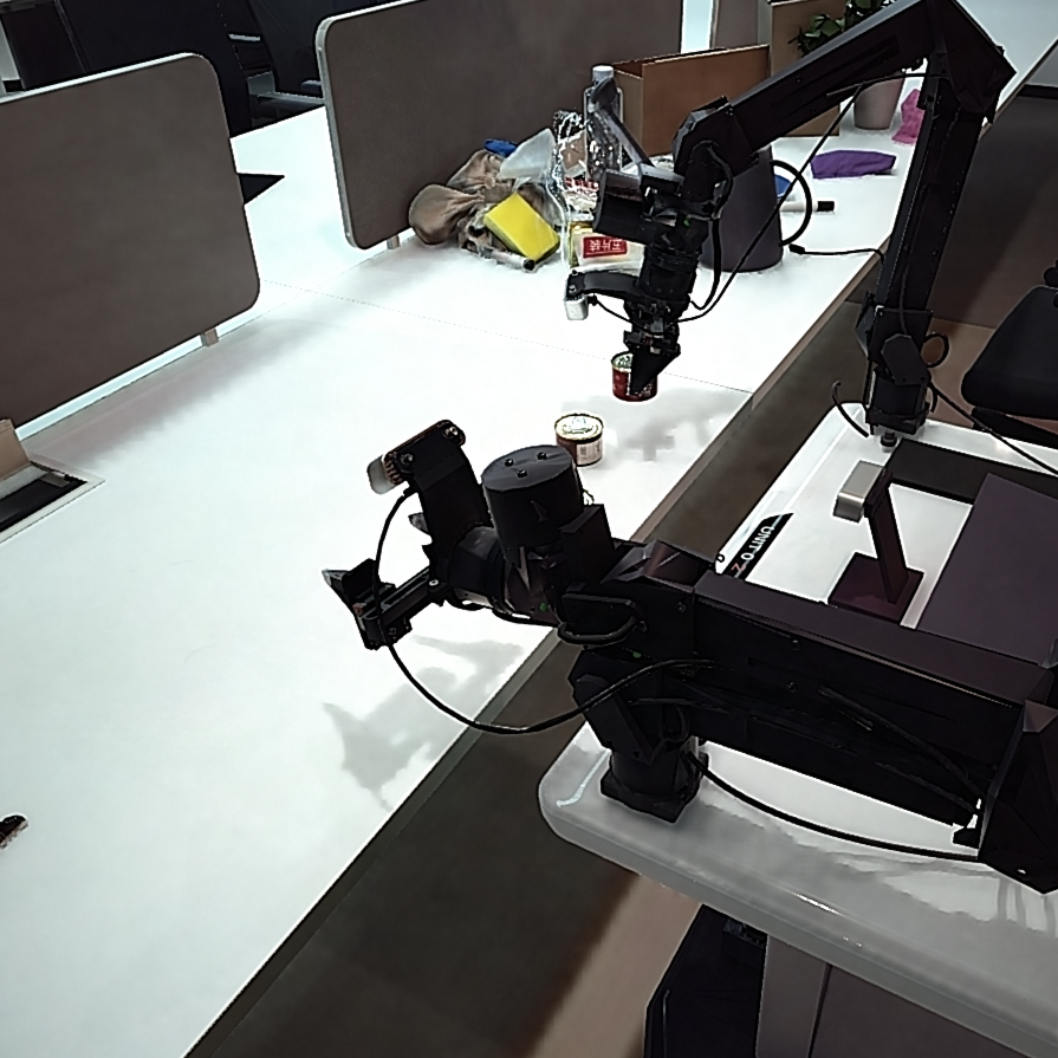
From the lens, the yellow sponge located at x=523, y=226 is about 5.1 ft away.
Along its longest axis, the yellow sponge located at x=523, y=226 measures 0.4 ft.
